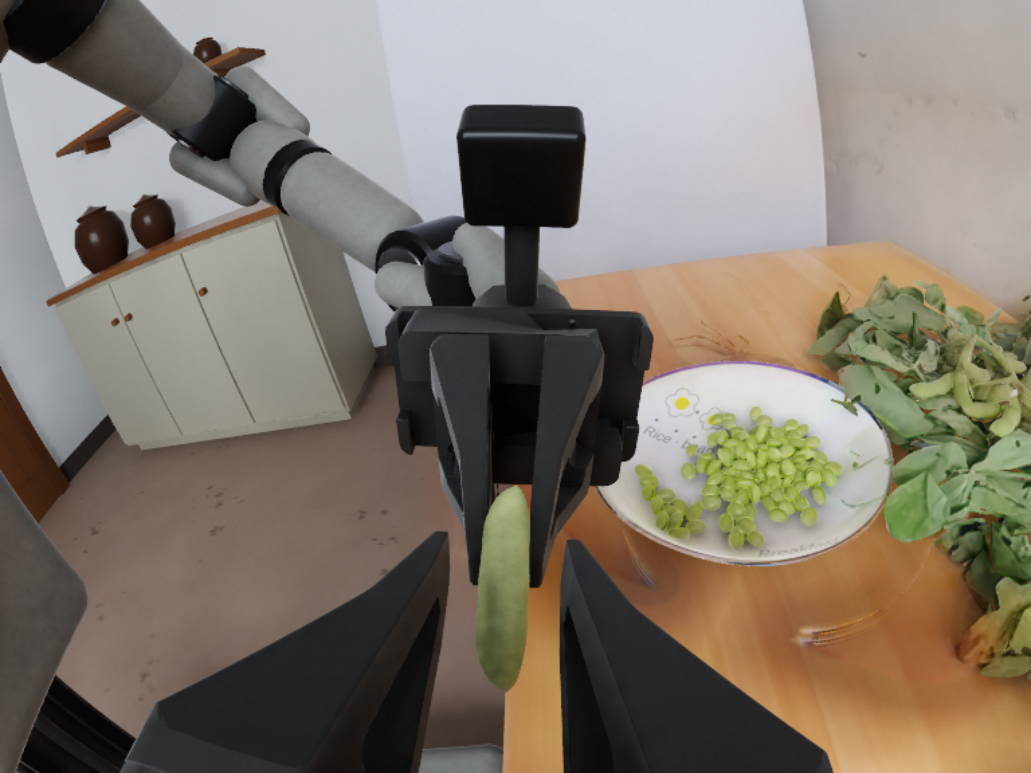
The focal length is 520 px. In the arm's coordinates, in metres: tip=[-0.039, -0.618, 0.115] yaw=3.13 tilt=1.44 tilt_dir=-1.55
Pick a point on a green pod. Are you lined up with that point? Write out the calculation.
Green pod: pixel (501, 561)
Where the gripper would land if lowered vertically: (519, 596)
Offset right in the image ≈ -0.004 m
Offset up in the image ≈ 0.008 m
Image right, in the arm's axes = (cos(yaw), sin(yaw)) = (cos(3.13), sin(3.13)) = (-1.000, 0.012)
Image up, in the arm's axes = (-sin(yaw), cos(yaw)) = (-0.012, -1.000)
Move = offset right · image right + offset up · image up = -0.004 · (-1.000, 0.012) + 0.008 · (-0.012, -1.000) = (0.004, -0.008) m
Target = tip + move = (-0.039, -0.618) + (0.004, -0.008) = (-0.035, -0.626) m
Distance to move = √(0.004² + (-0.008)²) = 0.009 m
Lined up (within 0.02 m)? 0.009 < 0.02, so yes
